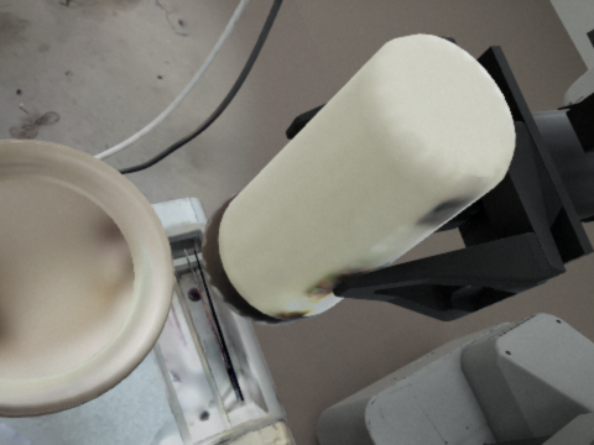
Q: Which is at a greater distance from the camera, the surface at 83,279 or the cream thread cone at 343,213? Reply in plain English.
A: Measured from the camera, the farther of the surface at 83,279 and the cream thread cone at 343,213 is the surface at 83,279.
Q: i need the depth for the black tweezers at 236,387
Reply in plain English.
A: The photo places the black tweezers at 236,387 at a depth of 21.1 inches.
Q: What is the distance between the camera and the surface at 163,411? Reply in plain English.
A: In camera coordinates, the surface at 163,411 has a depth of 19.4 inches.
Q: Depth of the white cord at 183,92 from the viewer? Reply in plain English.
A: The estimated depth of the white cord at 183,92 from the camera is 19.7 inches.
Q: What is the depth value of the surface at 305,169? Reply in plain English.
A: Seen from the camera, the surface at 305,169 lies at a depth of 8.8 inches.
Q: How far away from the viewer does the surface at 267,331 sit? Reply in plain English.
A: The surface at 267,331 has a depth from the camera of 55.7 inches.
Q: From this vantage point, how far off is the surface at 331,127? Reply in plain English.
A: The distance between the lens and the surface at 331,127 is 8.3 inches.
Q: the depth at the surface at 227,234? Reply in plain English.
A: The distance between the lens and the surface at 227,234 is 11.1 inches.
